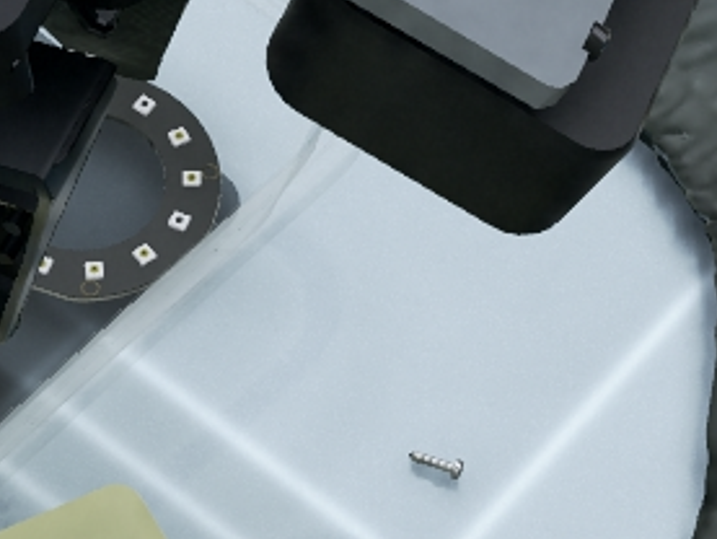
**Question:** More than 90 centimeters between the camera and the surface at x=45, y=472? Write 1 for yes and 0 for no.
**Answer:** 0

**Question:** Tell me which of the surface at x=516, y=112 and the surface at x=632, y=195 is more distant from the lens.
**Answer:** the surface at x=632, y=195

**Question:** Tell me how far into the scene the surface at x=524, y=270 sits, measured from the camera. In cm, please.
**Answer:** roughly 56.5 centimeters

